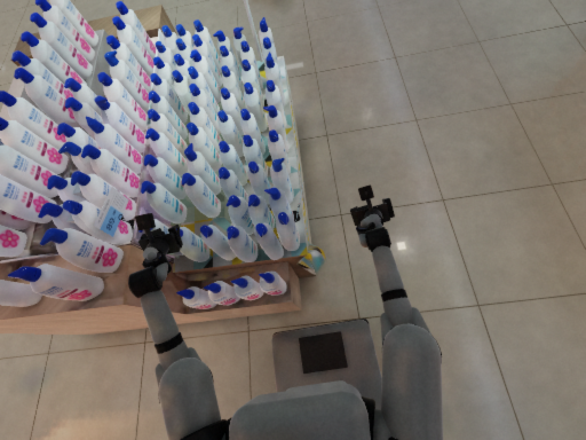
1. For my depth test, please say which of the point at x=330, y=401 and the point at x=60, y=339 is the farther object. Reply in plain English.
Between the point at x=330, y=401 and the point at x=60, y=339, the one lying at greater depth is the point at x=60, y=339.
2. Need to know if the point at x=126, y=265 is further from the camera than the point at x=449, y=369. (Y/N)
N
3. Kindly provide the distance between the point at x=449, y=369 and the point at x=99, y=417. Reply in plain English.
Straight-line distance, the point at x=449, y=369 to the point at x=99, y=417: 1.81 m.
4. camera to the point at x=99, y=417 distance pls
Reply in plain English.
From the viewpoint of this photo, the point at x=99, y=417 is 1.52 m away.
